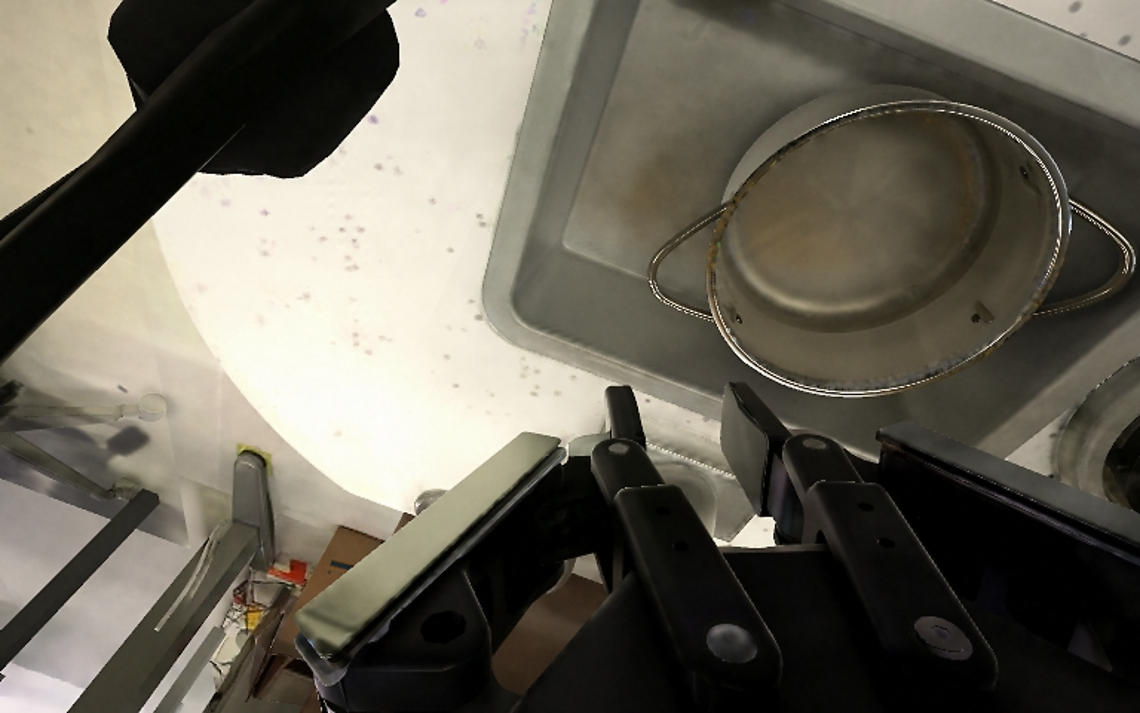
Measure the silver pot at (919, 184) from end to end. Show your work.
True size ≈ 13.2 cm
Opposite edges: (762, 135), (984, 357)
Size in the image = √((984 − 762)² + (357 − 135)²) = 314 px
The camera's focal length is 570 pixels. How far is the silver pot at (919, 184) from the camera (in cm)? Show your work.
Depth = focal length × true size / size in the image = 570 × 13.2 / 314 = 24.0 cm
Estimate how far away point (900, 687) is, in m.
0.068
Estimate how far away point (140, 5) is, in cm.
4.0
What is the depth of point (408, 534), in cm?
8.9
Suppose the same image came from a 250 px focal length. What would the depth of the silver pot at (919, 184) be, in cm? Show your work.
Depth = focal length × true size / size in the image = 250 × 13.2 / 314 = 10.5 cm
